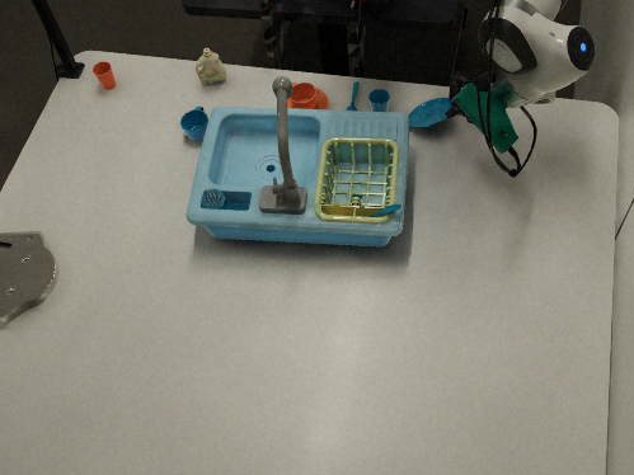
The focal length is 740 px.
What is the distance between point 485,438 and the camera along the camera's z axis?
116.5 centimetres

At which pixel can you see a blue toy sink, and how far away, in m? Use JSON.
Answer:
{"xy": [233, 136], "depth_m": 1.474}

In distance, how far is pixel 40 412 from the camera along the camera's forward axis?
4.110 ft

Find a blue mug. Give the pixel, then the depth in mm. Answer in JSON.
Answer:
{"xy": [188, 123], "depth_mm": 1539}

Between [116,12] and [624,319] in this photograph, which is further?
[116,12]

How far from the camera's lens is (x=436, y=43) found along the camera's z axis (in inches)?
88.46

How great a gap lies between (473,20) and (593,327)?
159.2 centimetres

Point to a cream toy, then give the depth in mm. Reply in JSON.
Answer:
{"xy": [219, 74], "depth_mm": 1583}

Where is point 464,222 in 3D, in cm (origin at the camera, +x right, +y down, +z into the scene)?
(27.4, -2.7, 137.5)

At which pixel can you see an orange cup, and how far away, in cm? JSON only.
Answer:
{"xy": [102, 75], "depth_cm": 158.7}

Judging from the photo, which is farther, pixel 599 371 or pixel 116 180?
pixel 116 180

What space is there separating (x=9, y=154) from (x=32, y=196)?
1049 millimetres

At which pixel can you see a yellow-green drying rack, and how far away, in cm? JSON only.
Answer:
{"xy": [342, 211], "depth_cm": 130.8}

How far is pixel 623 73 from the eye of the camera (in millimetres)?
1525

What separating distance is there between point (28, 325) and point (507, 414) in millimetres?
860

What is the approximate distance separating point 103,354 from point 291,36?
53.35 inches

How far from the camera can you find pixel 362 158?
55.38 inches

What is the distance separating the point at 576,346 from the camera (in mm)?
1232

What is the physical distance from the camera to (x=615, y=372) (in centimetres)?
117.4

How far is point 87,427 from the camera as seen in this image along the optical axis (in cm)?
123.1

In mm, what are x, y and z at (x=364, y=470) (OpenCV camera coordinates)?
(74, 367, 1155)

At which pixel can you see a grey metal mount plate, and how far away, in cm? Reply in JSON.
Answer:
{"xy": [4, 283], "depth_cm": 136.7}

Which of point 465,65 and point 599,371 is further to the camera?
point 465,65
